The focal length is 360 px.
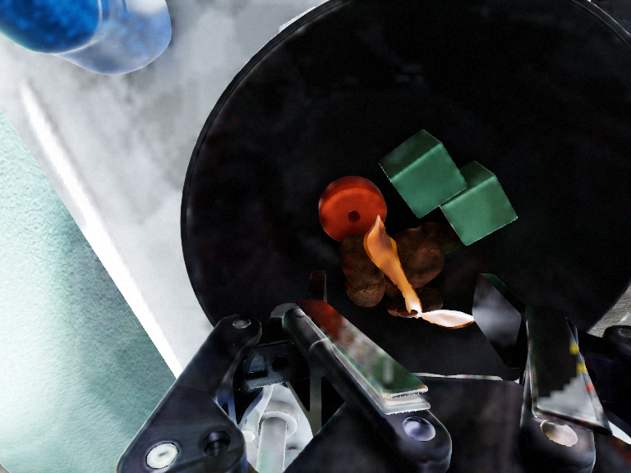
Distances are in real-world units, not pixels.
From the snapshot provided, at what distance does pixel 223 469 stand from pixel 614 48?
0.483 ft

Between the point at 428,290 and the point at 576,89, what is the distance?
0.11m

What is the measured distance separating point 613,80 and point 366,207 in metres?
0.10

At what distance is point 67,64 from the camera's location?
0.18m

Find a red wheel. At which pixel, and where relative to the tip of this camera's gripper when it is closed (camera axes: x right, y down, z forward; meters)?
[342,211], offset (-0.026, -0.035, 0.002)

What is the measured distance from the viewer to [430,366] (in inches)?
7.23

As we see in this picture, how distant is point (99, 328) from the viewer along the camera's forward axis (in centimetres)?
47.9

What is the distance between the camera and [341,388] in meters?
0.08

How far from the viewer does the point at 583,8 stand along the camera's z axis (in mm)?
96

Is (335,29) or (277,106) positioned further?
(277,106)

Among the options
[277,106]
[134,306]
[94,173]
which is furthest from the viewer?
[134,306]

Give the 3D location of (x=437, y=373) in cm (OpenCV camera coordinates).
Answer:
(6.1, 6.8, 18.0)

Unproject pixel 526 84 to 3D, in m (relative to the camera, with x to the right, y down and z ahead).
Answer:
(0.084, -0.060, 0.143)

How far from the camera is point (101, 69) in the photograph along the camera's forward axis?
0.13m

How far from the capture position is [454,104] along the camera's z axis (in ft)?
0.54

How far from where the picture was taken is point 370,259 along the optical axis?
0.17 metres

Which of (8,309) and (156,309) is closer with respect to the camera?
(156,309)

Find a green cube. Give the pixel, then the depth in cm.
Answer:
(481, 216), 16.1 cm
